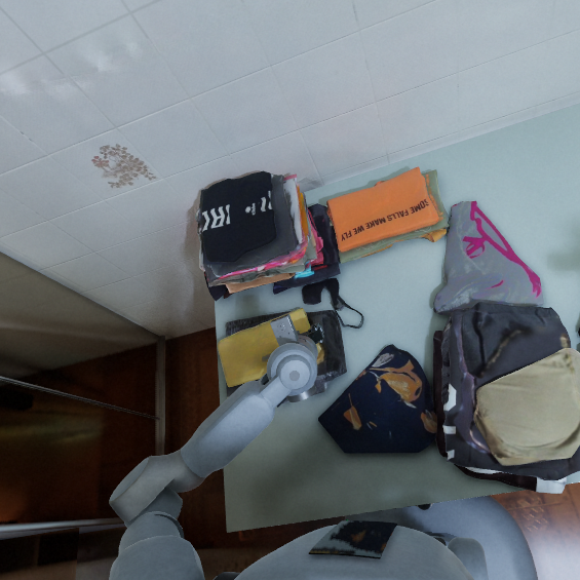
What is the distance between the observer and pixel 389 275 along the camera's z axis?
3.784ft

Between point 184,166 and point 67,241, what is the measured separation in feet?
1.674

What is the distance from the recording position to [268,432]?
1.095 m

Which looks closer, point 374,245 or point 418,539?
point 418,539

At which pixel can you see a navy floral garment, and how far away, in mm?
[369,423], 1009 mm

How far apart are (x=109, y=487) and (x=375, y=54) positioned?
1.592 metres

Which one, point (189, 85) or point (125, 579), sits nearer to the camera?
point (125, 579)

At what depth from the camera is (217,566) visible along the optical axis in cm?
172.0

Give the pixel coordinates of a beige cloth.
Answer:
(536, 401)

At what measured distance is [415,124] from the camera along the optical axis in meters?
1.172

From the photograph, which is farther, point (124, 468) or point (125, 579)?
point (124, 468)

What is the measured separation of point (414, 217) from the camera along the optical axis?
1.127m

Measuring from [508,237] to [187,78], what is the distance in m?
0.831

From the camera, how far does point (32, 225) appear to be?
1.343 metres

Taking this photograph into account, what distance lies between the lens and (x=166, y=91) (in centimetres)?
100.0

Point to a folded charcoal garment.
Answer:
(507, 346)

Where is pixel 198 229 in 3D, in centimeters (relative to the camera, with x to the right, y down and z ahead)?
(-24.6, -16.4, 121.8)

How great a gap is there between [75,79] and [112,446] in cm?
126.4

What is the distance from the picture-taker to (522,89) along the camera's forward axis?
1111 mm

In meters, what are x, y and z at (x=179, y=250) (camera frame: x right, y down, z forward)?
(-0.381, -0.135, 1.555)
